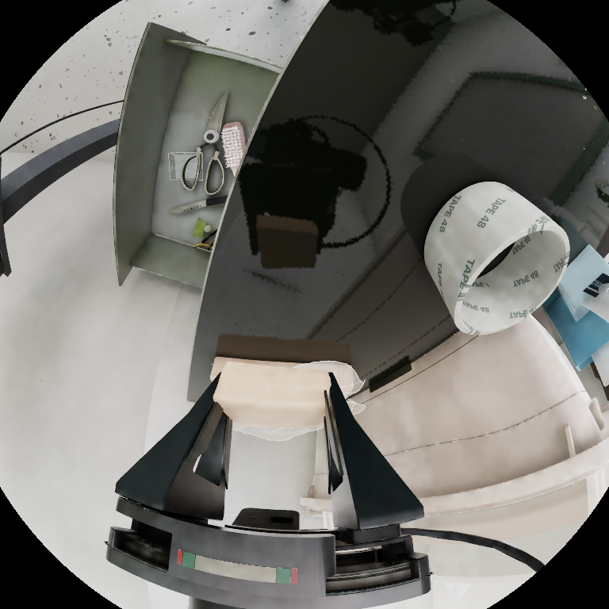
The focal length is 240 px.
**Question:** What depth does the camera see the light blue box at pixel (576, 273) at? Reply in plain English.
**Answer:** Around 11.7 cm.

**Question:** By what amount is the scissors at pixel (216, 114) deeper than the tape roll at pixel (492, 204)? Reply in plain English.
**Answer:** By about 19.1 cm.

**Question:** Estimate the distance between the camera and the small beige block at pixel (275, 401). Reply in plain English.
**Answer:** Approximately 9.7 cm.

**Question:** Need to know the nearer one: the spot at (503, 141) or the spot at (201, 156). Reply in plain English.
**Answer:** The spot at (503, 141), by the look of it.

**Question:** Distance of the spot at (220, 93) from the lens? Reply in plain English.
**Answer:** 25.4 cm, roughly.

